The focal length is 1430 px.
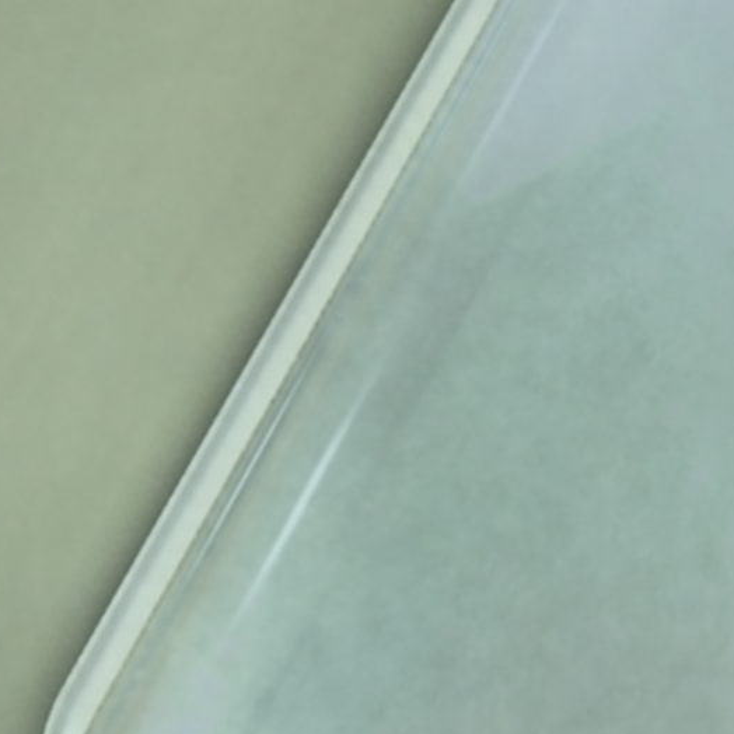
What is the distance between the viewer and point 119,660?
0.116m

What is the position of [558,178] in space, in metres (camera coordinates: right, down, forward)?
(0.016, -0.015, 0.117)

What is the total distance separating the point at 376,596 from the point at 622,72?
0.156 ft

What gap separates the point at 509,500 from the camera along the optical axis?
0.371 ft

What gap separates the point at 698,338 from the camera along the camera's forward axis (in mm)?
120

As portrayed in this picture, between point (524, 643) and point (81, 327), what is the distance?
0.175 feet

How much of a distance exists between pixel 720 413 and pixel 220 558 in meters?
0.044

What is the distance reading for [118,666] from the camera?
11.5 cm

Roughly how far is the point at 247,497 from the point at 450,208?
0.092ft

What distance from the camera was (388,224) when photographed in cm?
11.6

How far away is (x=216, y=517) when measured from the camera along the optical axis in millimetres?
111

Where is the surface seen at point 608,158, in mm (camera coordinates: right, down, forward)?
(20, -17, 118)

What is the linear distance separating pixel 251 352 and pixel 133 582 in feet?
0.092

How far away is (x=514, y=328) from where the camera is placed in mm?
114

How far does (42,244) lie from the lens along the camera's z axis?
0.138 meters

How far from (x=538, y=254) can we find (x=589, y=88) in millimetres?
15

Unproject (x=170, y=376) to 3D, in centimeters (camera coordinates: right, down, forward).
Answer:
(-1.9, 0.1, 14.0)

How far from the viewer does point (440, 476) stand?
11.2 centimetres
